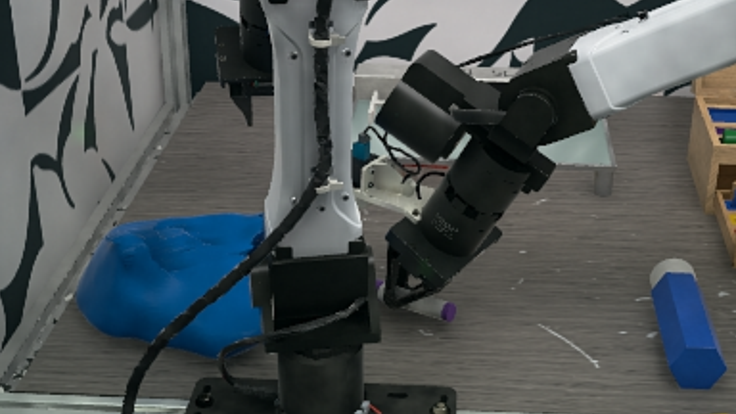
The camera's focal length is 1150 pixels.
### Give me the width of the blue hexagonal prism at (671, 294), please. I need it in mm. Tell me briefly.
About 43 millimetres across.

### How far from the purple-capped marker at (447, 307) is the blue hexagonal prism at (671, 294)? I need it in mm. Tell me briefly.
Around 192 millimetres, point to point.

